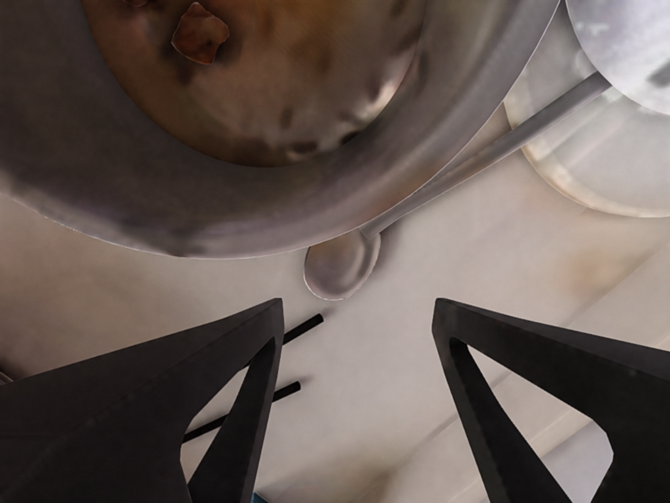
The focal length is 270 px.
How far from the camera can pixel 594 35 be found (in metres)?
0.108

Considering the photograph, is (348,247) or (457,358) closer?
(457,358)

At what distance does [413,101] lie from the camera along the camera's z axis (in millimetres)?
120

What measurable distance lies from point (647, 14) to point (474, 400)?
0.141 m

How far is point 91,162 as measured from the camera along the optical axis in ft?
0.343

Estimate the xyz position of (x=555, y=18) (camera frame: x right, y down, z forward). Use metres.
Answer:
(0.096, -0.101, 0.117)

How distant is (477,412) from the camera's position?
71 mm

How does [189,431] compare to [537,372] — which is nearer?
[537,372]

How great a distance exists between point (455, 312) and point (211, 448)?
0.074 metres

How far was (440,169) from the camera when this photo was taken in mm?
87

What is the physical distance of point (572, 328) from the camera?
179 millimetres

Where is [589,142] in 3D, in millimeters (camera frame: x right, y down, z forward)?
(124, -53, 132)

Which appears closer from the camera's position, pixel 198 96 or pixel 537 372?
pixel 537 372

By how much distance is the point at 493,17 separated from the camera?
8.4 centimetres

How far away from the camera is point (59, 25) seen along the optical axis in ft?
0.389

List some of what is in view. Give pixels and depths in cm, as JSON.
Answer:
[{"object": "steel spoon", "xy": [328, 281], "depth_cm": 16.2}]

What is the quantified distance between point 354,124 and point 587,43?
101 mm

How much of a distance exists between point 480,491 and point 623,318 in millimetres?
138
